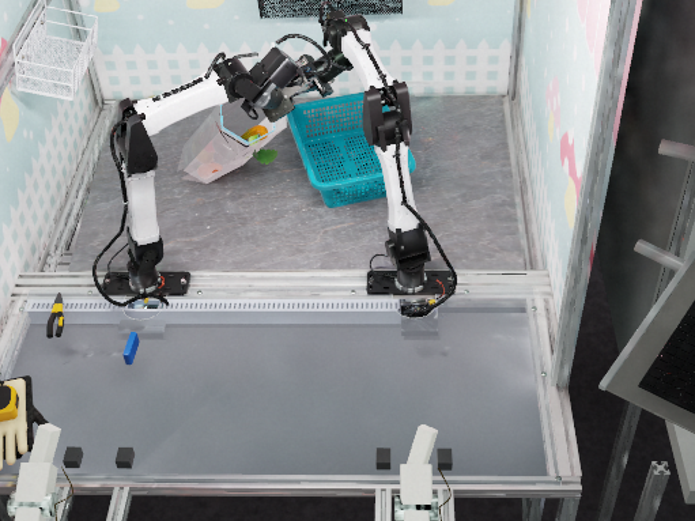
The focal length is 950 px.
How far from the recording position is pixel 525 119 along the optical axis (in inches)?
101.81

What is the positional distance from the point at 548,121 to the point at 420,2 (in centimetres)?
62.4

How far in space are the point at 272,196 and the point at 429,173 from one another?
406mm

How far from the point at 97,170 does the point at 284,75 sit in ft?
2.548

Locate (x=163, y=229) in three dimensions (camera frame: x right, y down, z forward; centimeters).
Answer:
(-45.0, -7.7, 234.6)

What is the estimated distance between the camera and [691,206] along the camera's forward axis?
1664mm

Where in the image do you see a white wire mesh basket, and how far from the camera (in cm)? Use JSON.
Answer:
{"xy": [85, 56], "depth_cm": 225.4}

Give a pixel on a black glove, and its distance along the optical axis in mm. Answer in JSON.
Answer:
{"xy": [30, 411], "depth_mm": 1935}

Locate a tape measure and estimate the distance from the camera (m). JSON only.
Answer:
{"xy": [0, 396], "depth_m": 1.909}

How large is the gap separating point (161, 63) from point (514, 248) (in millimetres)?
1167

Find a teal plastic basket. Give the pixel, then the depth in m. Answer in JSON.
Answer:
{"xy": [295, 121], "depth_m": 2.516}

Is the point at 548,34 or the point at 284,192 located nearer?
the point at 548,34

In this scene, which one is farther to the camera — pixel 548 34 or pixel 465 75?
pixel 465 75

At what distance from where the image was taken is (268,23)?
262.2 centimetres

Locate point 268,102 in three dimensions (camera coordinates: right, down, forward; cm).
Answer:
(-16.4, -32.9, 199.4)

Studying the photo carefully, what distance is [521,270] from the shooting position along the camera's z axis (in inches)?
86.23

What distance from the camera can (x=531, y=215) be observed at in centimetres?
236.0

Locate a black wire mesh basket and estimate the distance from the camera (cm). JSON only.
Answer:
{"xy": [374, 6], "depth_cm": 241.1}

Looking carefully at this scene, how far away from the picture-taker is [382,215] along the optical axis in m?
2.346

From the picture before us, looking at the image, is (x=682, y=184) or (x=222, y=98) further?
(x=222, y=98)

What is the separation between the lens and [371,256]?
224.4cm

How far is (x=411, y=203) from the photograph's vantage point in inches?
81.06
